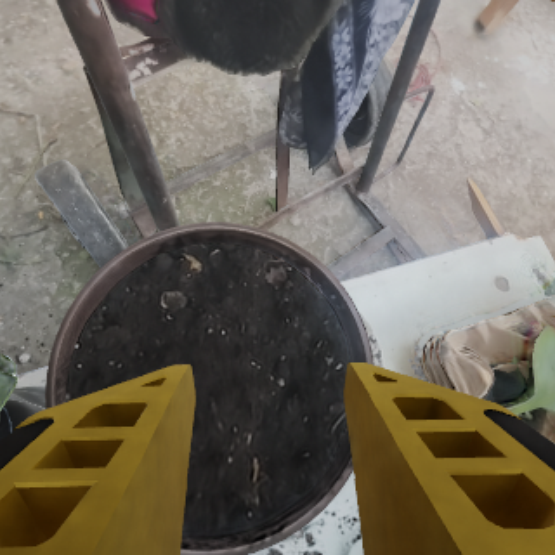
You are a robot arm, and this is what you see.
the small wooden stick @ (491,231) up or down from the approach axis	down
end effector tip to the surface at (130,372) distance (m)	0.099
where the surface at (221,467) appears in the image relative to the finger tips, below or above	below
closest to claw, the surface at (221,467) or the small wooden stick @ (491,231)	surface at (221,467)
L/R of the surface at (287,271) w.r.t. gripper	right
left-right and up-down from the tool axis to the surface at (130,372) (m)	left: 0.066, down: 0.051
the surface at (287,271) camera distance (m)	0.188
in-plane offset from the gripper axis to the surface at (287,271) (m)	right: 0.010, down: 0.019
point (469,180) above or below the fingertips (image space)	above
